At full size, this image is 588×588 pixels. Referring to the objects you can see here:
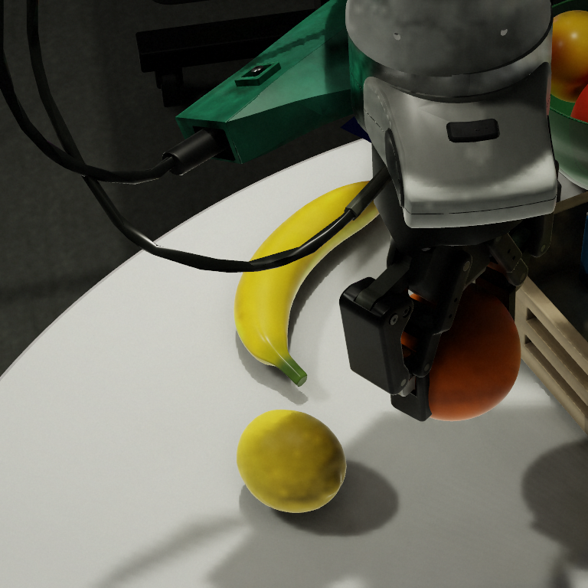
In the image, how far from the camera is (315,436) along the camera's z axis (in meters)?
0.867

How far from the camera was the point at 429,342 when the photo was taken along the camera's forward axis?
30.64 inches

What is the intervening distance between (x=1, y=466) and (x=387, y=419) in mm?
224

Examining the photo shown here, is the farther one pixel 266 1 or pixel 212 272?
pixel 266 1

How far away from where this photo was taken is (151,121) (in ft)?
7.799

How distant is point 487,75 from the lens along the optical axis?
659 millimetres

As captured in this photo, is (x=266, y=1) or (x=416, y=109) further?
(x=266, y=1)

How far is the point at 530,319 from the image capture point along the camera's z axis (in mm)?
944

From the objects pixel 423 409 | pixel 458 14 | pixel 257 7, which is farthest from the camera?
pixel 257 7

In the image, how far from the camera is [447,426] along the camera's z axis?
3.068 ft

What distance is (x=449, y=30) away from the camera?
2.120ft

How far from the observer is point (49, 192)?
2.268m

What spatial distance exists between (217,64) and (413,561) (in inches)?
66.63

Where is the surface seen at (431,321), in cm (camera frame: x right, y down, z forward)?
(6.6, 1.3, 77.3)

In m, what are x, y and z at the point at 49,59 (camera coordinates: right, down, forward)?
(-0.379, -0.363, 2.506)

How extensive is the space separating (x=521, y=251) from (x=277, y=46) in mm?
168

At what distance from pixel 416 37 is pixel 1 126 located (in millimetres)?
1805

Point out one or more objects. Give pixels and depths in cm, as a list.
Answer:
- yellow lemon [308, 452]: 86.1 cm
